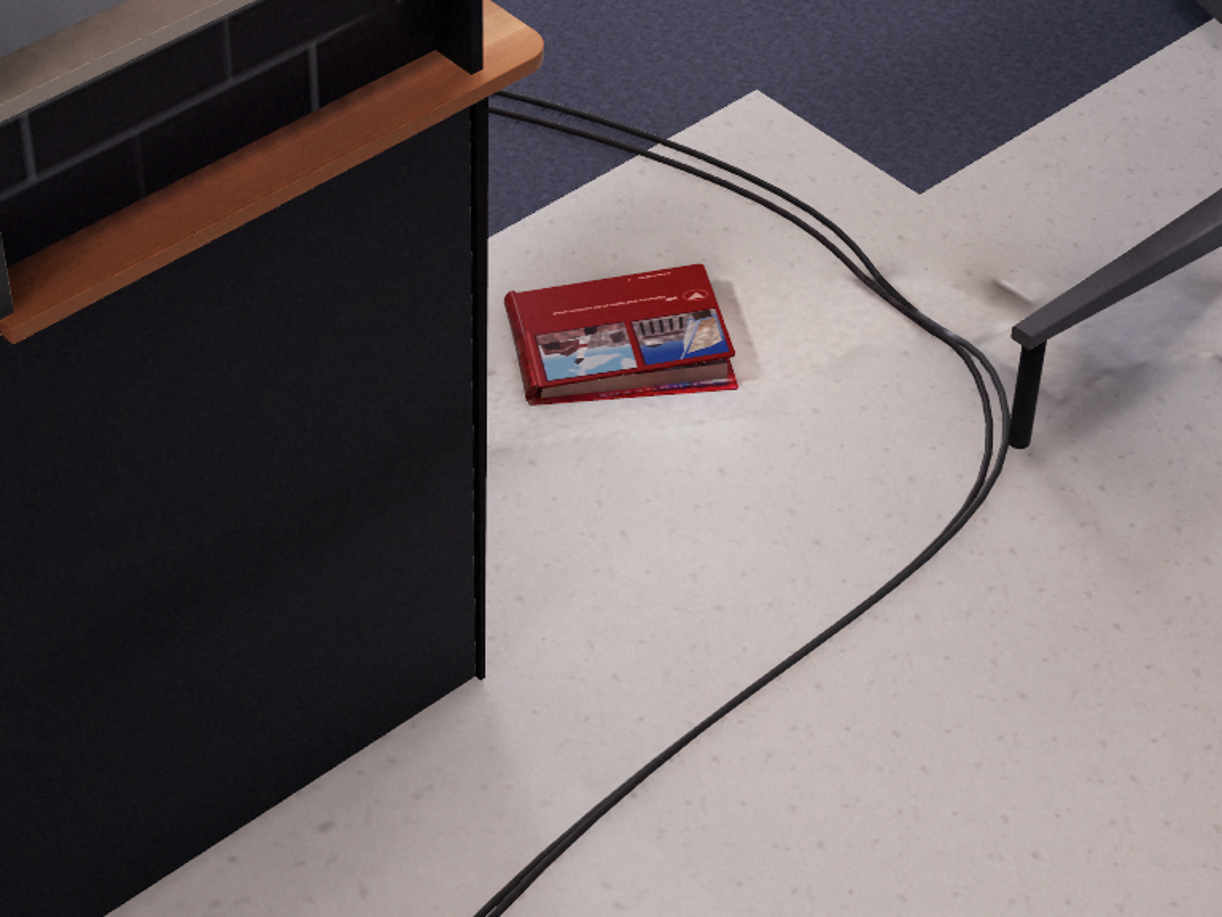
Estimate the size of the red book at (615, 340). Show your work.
Real span ≈ 16.6 cm
Endpoints: (517, 355), (725, 325)
Span in the image = sqrt((725 - 517)^2 + (355 - 325)^2) = 210 px
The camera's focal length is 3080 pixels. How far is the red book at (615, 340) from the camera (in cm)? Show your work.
Depth = focal length * real span / span in the image = 3080 * 16.6 / 210 = 243.5 cm
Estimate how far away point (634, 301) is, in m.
2.452
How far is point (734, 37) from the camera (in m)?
2.755
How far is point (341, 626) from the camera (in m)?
2.028
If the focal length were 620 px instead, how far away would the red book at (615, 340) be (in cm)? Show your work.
Depth = focal length * real span / span in the image = 620 * 16.6 / 210 = 49.0 cm
